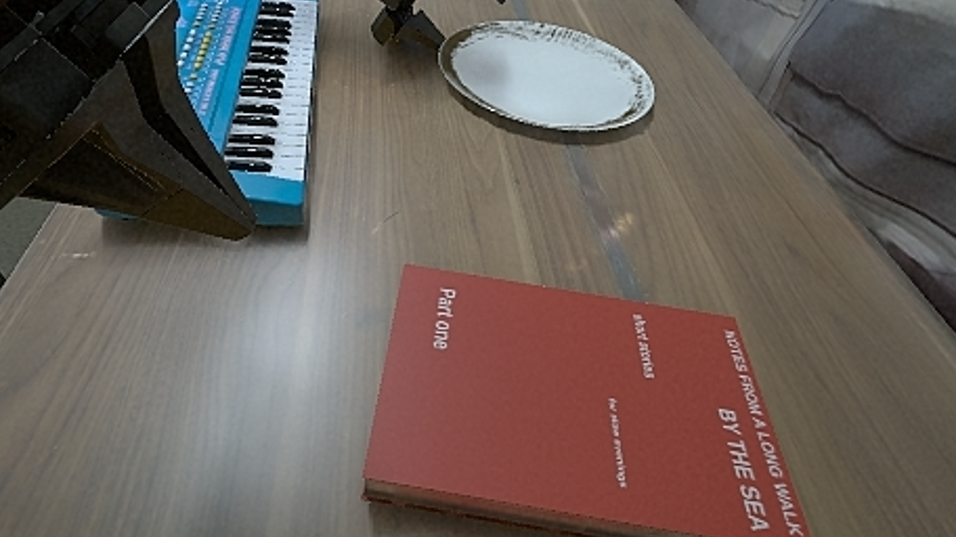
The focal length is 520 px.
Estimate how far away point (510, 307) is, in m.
0.355
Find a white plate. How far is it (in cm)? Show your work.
Position in the image: (516, 70)
Endpoints: (438, 54), (653, 97)
Apparent span = sqrt((653 - 438)^2 + (97 - 54)^2) = 219 px
Actual span ≈ 26.3 cm
Distance = focal length * actual span / apparent span = 520 * 26.3 / 219 = 62.4 cm
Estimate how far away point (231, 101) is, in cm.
47.3
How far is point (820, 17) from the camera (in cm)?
56.6
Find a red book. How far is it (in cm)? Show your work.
Position in the image: (642, 405)
Endpoints: (382, 380), (779, 448)
Apparent span = sqrt((779 - 382)^2 + (448 - 380)^2) = 403 px
Actual span ≈ 23.8 cm
Distance = focal length * actual span / apparent span = 520 * 23.8 / 403 = 30.7 cm
